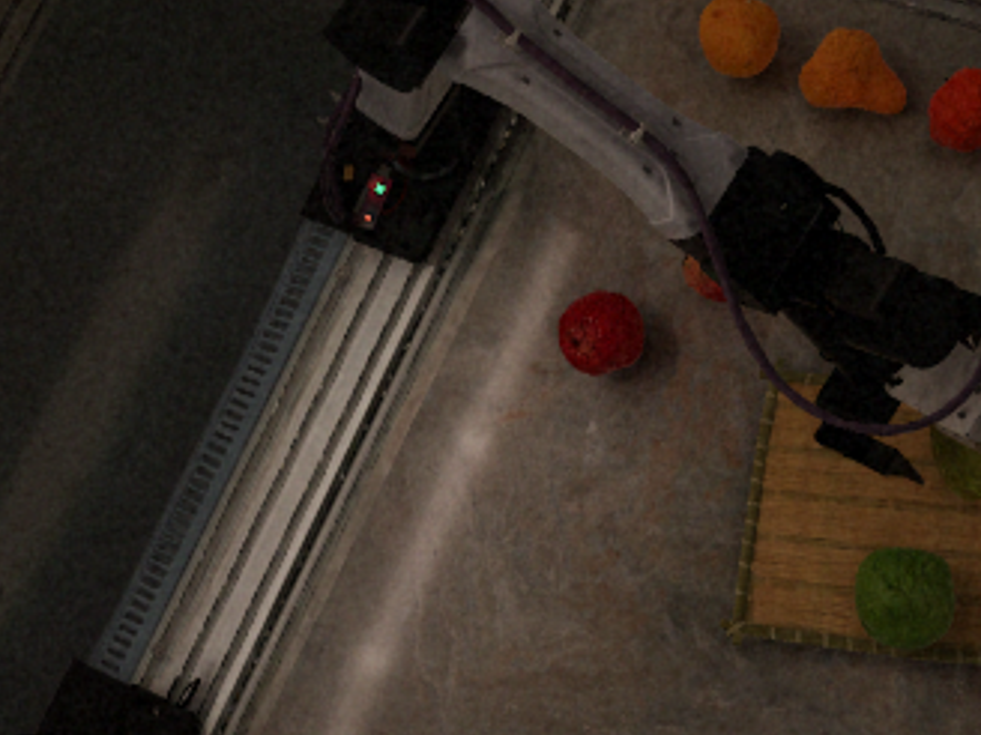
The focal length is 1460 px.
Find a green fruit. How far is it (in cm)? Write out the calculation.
Location: (886, 581)
Opposite edges: (904, 547), (904, 648)
Apparent size = 648 - 547 = 101 px
Real size: about 7.1 cm
Depth = focal length * real size / apparent size = 1460 * 7.1 / 101 = 102.6 cm
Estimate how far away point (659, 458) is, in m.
1.158
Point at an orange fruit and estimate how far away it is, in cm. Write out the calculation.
Location: (737, 34)
Opposite edges: (700, 35), (779, 35)
Apparent size = 779 - 700 = 79 px
Real size: about 6.4 cm
Depth = focal length * real size / apparent size = 1460 * 6.4 / 79 = 118.3 cm
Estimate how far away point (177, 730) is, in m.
1.170
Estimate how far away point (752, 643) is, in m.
1.106
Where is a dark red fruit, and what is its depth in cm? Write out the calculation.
Location: (602, 330)
Opposite edges: (559, 347), (642, 316)
Apparent size = sqrt((642 - 559)^2 + (347 - 316)^2) = 89 px
Real size: about 6.9 cm
Depth = focal length * real size / apparent size = 1460 * 6.9 / 89 = 113.2 cm
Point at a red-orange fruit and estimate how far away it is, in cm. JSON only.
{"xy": [961, 118], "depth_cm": 111.8}
